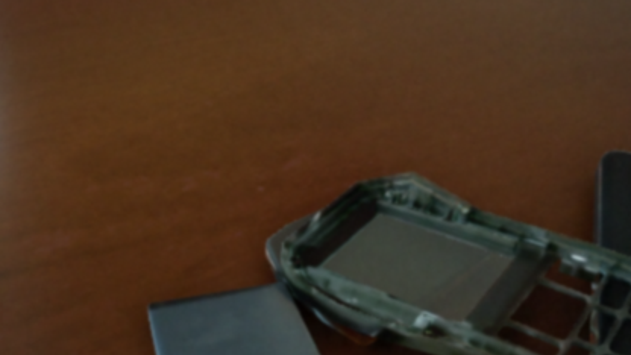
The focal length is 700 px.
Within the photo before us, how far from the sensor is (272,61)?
1.149 ft

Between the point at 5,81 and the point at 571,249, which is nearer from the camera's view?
the point at 571,249

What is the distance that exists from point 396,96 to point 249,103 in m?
0.070

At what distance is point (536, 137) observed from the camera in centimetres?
30.9

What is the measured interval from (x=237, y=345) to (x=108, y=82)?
0.562ft

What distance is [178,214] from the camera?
237 mm

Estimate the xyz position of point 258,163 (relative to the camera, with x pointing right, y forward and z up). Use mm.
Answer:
(-22, 270, 5)

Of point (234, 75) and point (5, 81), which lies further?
point (234, 75)

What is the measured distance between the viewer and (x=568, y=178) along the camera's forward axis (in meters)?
0.281

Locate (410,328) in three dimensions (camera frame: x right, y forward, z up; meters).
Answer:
(0.024, 0.177, -0.039)

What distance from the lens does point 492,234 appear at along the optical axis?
21.4 centimetres

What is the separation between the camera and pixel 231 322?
0.190 meters

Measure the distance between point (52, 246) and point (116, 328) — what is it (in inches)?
1.68

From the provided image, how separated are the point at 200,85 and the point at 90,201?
98 mm

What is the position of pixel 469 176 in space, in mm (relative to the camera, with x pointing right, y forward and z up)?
(61, 275, 0)

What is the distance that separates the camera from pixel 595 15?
0.460 meters

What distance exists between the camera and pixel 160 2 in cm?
40.3

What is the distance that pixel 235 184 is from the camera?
256mm

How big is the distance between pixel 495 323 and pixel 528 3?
1.098 ft

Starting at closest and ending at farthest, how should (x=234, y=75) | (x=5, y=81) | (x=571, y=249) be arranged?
(x=571, y=249), (x=5, y=81), (x=234, y=75)

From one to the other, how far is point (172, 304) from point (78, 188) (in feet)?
0.238

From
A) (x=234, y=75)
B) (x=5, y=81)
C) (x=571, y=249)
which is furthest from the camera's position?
(x=234, y=75)
